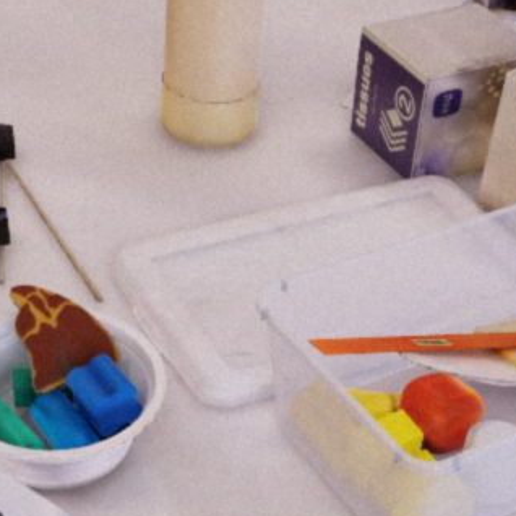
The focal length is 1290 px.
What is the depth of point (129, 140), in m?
1.24
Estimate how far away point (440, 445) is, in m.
0.92
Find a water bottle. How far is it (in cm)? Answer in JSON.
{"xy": [213, 99], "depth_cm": 120.3}
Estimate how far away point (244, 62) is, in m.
1.19
